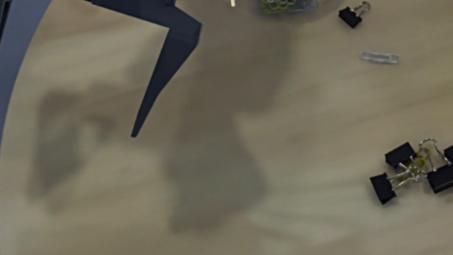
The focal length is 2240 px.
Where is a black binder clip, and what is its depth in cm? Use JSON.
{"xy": [385, 196], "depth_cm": 151.3}
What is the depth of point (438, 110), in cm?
155.9
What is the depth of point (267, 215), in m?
1.517
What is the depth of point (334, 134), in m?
1.550
